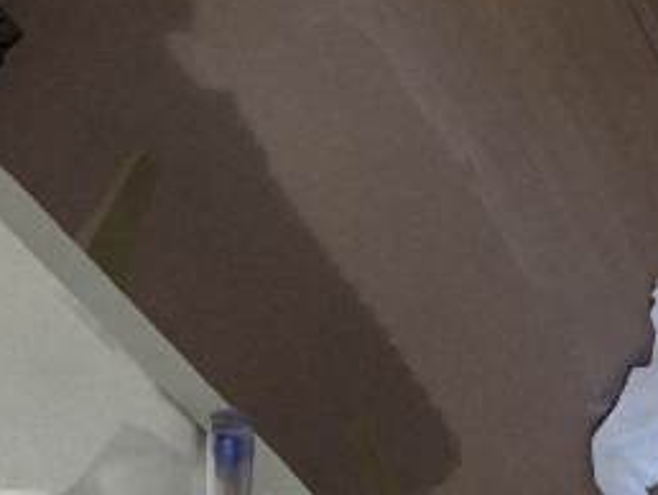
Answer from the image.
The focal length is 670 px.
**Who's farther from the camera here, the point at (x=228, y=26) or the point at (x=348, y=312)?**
point at (x=348, y=312)

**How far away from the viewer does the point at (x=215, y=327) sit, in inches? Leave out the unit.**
35.4

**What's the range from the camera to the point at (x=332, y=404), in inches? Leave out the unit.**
38.0

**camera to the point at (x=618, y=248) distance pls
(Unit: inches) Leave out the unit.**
38.3

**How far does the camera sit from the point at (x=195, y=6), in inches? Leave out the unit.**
30.7

